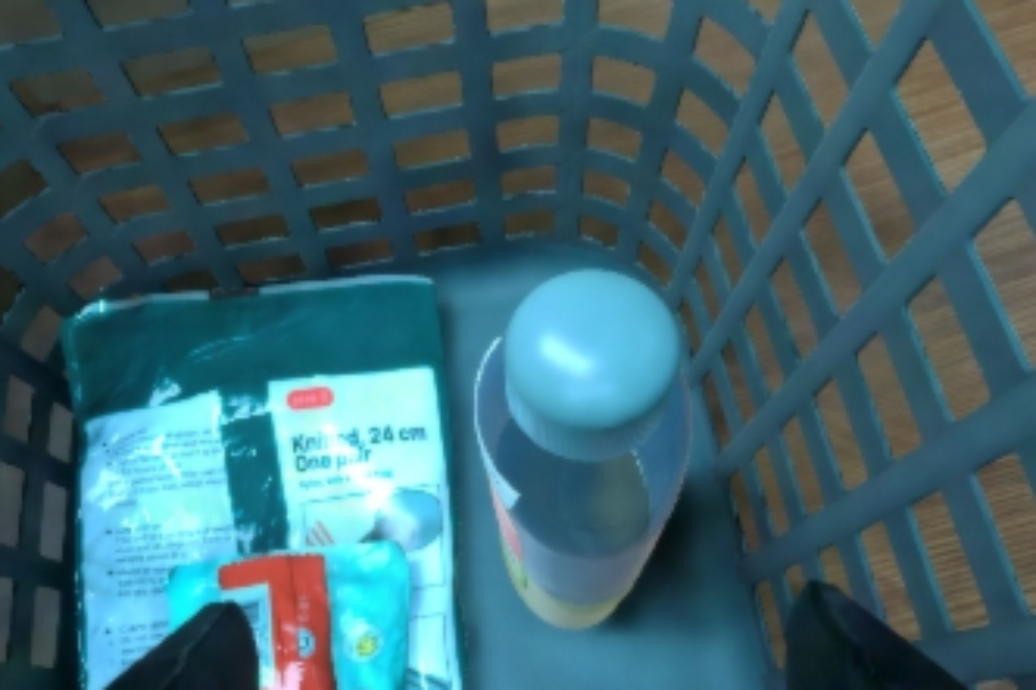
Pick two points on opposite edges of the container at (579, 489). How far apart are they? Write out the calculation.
Actual size: about 3.8 cm
Endpoints: (487, 466), (670, 512)
Size in the image = sqrt((670 - 487)^2 + (512 - 466)^2) = 189 px
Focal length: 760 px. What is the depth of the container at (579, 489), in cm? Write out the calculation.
Depth = focal length * actual size / size in the image = 760 * 3.8 / 189 = 15.3 cm
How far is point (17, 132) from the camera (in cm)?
22.5
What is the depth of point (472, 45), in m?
0.224
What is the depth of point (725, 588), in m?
0.262
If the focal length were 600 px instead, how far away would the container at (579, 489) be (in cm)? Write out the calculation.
Depth = focal length * actual size / size in the image = 600 * 3.8 / 189 = 12.1 cm
